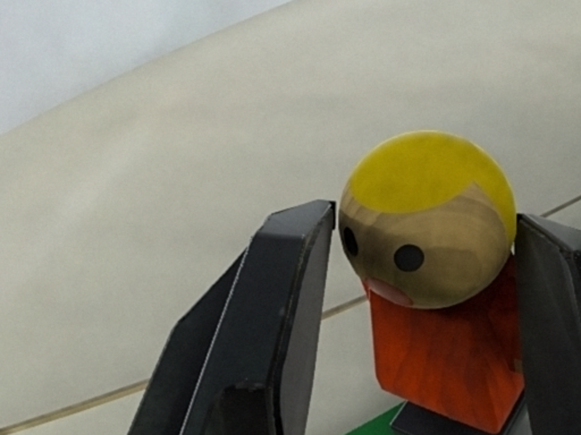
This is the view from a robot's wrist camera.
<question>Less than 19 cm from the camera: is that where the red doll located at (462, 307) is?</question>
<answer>yes</answer>
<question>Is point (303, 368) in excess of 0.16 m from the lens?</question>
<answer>no</answer>
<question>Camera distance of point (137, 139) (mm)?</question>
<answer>394 mm</answer>
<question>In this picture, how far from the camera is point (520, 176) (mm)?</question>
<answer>215 mm</answer>
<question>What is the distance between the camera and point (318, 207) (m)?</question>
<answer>0.094 m</answer>
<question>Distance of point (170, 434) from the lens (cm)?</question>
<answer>5.6 cm</answer>
